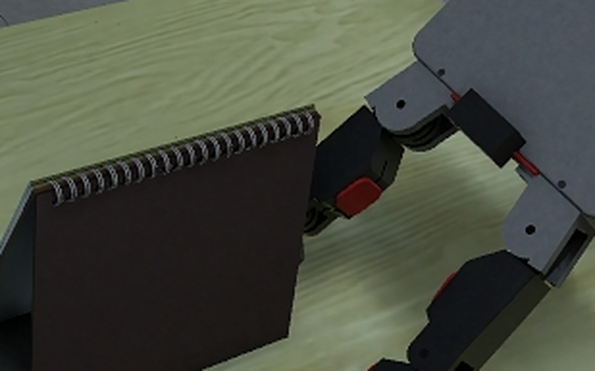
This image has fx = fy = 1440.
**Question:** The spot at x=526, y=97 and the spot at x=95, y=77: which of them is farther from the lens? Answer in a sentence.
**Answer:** The more distant is the spot at x=95, y=77.

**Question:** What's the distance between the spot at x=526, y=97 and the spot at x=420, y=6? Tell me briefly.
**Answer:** Close to 40.8 cm.

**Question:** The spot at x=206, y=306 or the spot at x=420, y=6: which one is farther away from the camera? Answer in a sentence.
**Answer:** The more distant is the spot at x=420, y=6.

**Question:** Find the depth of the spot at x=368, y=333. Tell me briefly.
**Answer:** Looks like 96.1 cm.

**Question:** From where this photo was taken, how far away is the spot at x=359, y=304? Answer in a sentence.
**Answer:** The spot at x=359, y=304 sits about 97.8 cm away.

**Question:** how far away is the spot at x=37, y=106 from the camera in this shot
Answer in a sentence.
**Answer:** It's about 103.4 cm away.

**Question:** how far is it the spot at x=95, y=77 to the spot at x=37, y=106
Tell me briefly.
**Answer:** About 5.9 cm.

